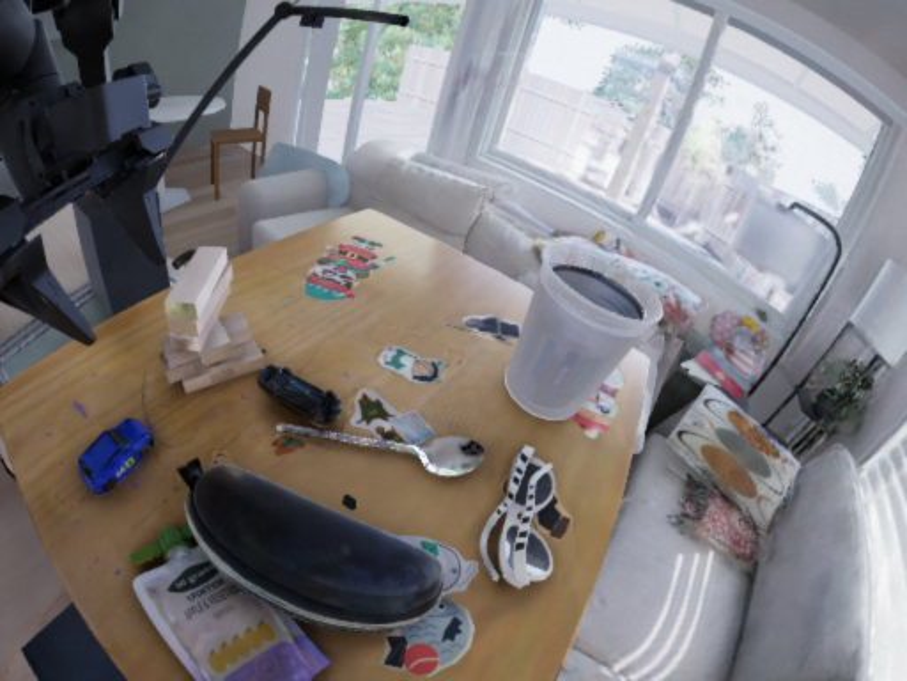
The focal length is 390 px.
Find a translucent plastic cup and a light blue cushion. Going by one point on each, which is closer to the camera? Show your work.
Translucent plastic cup: at (574, 350), depth ~ 30.2 cm
Light blue cushion: at (337, 197), depth ~ 193.7 cm
Comparison: 30.2 < 193.7
Answer: translucent plastic cup
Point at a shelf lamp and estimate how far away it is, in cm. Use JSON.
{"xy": [888, 291], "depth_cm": 79.6}
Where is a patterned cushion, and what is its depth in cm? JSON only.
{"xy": [732, 463], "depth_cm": 94.7}
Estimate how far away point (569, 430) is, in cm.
36.4
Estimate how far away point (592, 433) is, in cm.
36.8
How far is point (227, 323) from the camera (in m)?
0.288
